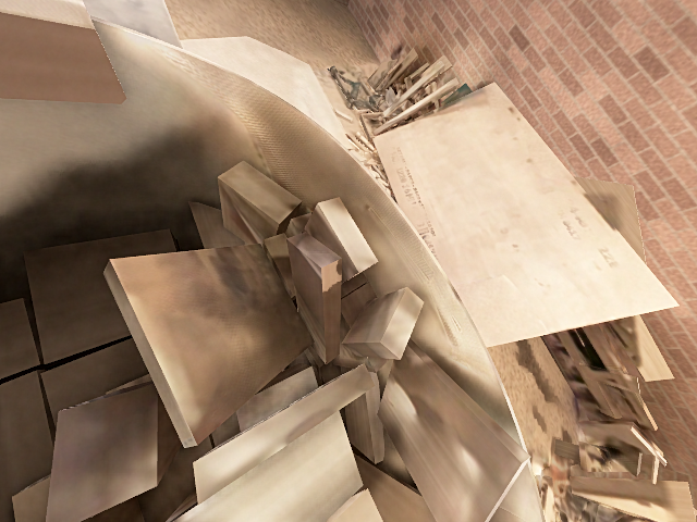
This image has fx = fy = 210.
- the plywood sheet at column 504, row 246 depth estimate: 1505 mm
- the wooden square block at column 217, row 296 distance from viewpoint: 141 mm
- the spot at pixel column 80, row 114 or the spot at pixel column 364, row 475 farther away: the spot at pixel column 364, row 475
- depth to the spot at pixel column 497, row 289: 1440 mm
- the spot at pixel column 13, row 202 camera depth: 163 mm
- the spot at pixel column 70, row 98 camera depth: 119 mm
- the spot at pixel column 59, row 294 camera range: 175 mm
